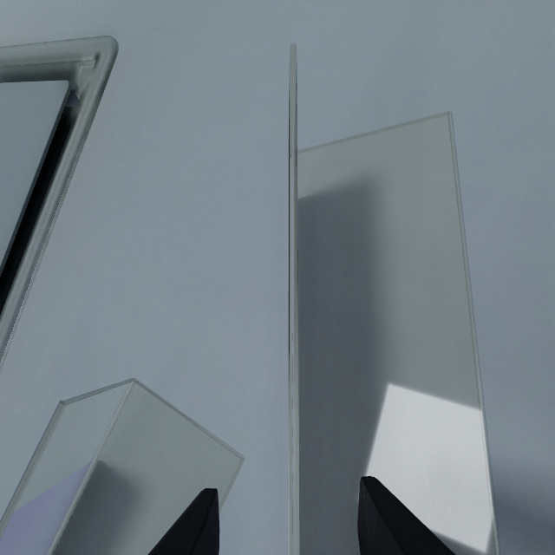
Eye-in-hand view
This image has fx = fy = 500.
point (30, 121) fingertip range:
0.234m.
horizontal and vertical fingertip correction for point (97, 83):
0.088m to the left, then 0.092m up.
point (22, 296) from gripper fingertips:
0.168m.
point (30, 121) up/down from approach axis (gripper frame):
0.075m up.
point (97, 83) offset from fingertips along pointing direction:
0.169m.
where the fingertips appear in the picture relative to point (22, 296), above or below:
Below.
